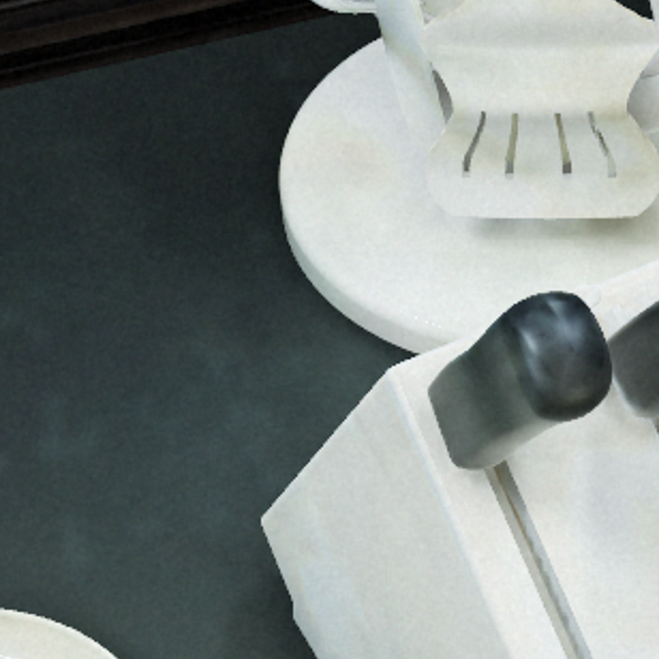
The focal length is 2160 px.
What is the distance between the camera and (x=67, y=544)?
0.50m

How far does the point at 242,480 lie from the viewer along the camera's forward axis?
1.680 ft

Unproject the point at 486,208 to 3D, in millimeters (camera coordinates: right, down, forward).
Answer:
(39, -30, 529)

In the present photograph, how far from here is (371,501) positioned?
0.38m

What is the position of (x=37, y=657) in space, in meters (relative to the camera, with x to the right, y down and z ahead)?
(-0.063, 0.071, 0.474)

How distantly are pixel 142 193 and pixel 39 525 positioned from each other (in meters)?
0.12

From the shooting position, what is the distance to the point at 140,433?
0.53m

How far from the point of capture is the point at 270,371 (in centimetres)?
53.7

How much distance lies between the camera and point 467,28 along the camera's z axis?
0.49 meters

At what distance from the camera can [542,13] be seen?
486 millimetres

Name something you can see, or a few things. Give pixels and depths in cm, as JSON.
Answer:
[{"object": "slotted turner", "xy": [499, 67], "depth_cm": 49.7}]

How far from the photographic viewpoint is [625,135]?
1.672 feet

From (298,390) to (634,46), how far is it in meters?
0.12
